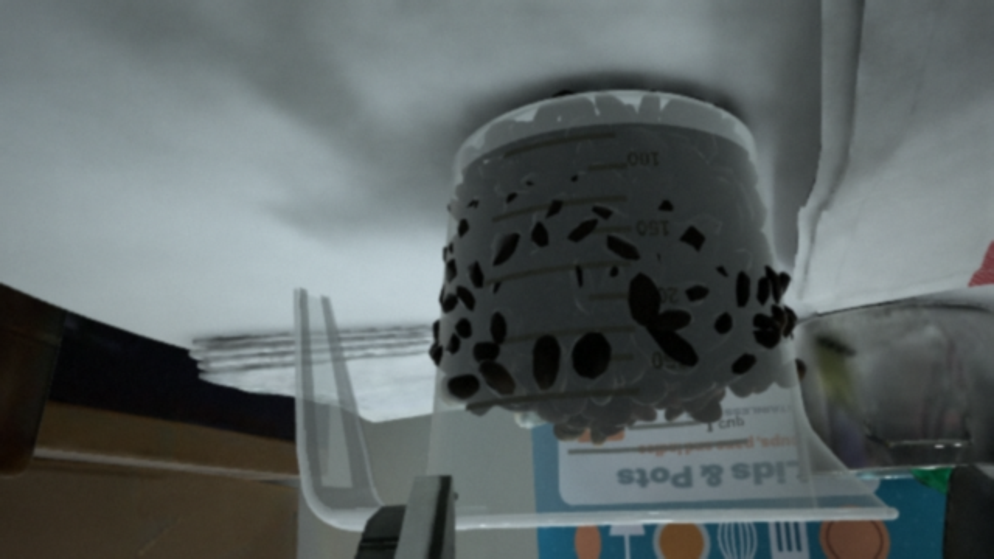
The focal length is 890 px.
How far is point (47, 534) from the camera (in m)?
0.743
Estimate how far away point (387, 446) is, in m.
1.124
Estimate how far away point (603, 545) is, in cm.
51.8
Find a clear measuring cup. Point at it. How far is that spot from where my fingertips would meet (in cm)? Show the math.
Where the fingertips would meet: at (683, 487), depth ≈ 16.8 cm
Clear measuring cup: at (735, 427), depth ≈ 15.4 cm
Forward = object depth - fingertip depth = 15.4 - 16.8 = -1.4 cm
Right of the fingertips ≈ 0.6 cm
Down from the fingertips ≈ -1.4 cm
Total distance = √(forward² + right² + down²) = √((-1.4)² + 0.6² + (-1.4)²) = 2.1 cm
